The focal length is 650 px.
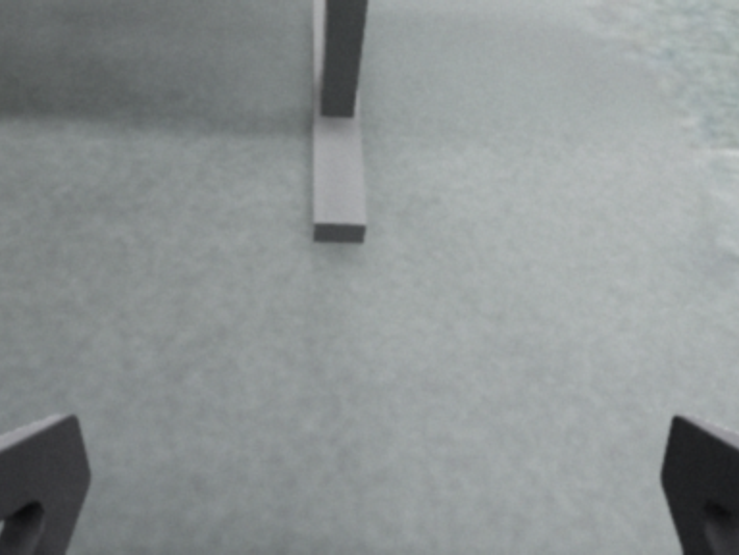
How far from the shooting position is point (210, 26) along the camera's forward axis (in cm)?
81.2

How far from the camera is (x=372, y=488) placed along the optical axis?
0.52 meters

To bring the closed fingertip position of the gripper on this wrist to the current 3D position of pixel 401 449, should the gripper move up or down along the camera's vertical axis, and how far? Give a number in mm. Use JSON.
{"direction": "down", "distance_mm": 114}

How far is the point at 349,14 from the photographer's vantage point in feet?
1.97

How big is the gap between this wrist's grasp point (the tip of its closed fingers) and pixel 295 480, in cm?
42.9

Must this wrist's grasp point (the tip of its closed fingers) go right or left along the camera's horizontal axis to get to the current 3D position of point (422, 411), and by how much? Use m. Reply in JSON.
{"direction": "right", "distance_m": 0.045}

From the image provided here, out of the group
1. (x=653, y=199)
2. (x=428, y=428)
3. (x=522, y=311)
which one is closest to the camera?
(x=428, y=428)

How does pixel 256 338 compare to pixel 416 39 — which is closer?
pixel 256 338

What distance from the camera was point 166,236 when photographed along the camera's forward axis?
24.80 inches

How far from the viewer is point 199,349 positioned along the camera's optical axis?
22.35 inches

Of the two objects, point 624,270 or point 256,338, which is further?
point 624,270

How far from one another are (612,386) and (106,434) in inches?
17.32

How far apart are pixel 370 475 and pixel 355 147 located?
337 millimetres

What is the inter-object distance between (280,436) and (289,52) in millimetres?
487

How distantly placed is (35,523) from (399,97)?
2.401 feet

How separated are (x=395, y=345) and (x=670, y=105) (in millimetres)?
528

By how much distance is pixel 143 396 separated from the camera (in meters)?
0.54

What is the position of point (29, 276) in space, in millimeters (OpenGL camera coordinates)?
(-303, 1, -589)

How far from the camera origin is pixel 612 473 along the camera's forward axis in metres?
0.55

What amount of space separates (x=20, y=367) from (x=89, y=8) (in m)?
0.48

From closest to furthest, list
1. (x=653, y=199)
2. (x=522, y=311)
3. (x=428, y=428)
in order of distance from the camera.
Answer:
(x=428, y=428), (x=522, y=311), (x=653, y=199)

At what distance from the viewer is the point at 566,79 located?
2.748 ft

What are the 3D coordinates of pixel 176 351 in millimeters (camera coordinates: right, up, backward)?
(-166, -64, -564)

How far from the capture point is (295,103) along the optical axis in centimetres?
75.3

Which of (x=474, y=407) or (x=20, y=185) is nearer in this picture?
(x=474, y=407)

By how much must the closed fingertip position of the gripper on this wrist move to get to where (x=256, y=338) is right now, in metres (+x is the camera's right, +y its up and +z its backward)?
(-0.101, -0.025, -0.470)

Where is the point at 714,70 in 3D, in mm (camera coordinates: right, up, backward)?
(483, 289, -890)
